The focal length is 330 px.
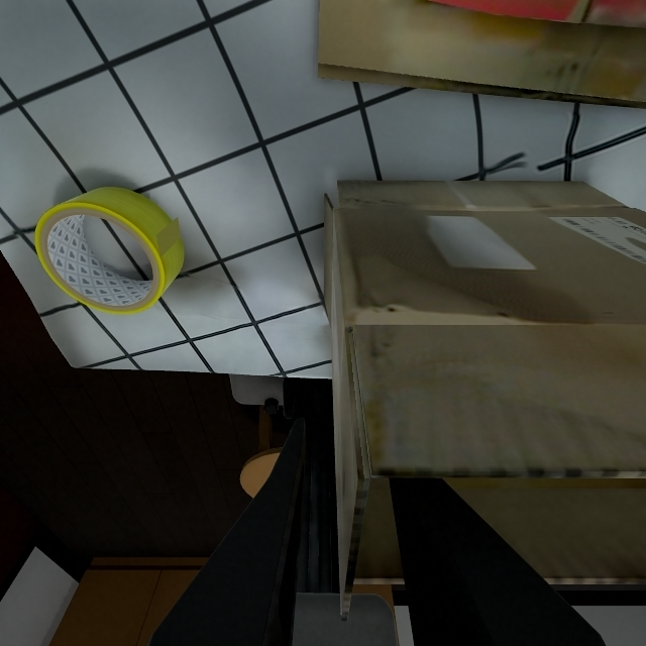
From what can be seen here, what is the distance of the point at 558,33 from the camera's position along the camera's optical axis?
203mm

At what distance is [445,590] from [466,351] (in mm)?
72

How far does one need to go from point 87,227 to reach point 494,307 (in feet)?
1.05

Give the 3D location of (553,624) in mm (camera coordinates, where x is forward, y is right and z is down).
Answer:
(57, 40, 52)

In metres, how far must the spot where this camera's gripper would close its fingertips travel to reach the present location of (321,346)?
0.23

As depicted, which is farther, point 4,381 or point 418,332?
point 4,381

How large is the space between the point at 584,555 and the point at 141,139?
0.35 m

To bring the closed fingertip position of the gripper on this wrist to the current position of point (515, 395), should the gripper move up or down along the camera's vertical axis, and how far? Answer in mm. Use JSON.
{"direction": "up", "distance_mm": 23}

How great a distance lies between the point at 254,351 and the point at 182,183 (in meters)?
0.18

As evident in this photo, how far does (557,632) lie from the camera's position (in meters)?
0.06

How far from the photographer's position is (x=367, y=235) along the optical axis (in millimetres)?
176

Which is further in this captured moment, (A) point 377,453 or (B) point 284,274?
(B) point 284,274

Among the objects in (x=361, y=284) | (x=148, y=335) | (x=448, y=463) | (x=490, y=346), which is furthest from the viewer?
(x=148, y=335)

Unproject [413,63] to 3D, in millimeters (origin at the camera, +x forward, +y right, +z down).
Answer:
(212, 58, -168)

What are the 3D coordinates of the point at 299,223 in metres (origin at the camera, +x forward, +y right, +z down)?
(0.281, -0.020, -0.085)

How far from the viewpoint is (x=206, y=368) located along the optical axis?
14.87 inches

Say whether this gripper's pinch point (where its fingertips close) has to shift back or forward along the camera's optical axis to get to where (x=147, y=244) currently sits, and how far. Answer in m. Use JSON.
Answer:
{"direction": "forward", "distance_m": 0.116}

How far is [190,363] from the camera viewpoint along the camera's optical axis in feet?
1.23

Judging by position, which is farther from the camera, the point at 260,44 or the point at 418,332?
the point at 260,44

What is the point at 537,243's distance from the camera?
0.548ft

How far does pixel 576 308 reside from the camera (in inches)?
4.60

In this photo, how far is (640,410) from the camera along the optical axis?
79 millimetres

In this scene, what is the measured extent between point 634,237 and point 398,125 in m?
0.16

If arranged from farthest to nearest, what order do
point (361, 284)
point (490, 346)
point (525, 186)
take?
1. point (525, 186)
2. point (361, 284)
3. point (490, 346)

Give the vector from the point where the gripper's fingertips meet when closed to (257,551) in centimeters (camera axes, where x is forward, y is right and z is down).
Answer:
(-5.9, -2.3, 0.8)

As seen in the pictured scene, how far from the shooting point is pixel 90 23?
0.680 ft

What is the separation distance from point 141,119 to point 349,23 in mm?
156
